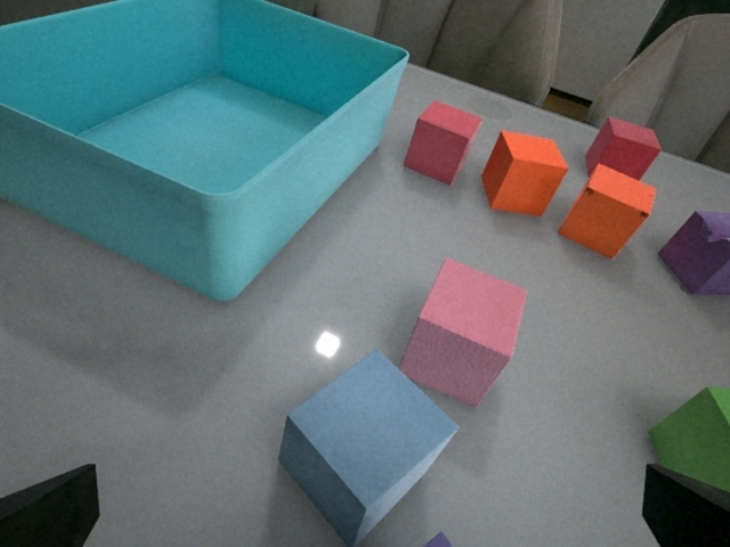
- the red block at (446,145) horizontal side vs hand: Right
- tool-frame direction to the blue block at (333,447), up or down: Down
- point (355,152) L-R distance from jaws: 1.1 cm left
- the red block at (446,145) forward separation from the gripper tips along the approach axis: 40.1 cm
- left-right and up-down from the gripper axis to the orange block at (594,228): 22.5 cm right and 3.7 cm up
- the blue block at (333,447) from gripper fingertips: 12.7 cm
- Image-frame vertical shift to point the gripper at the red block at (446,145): Up
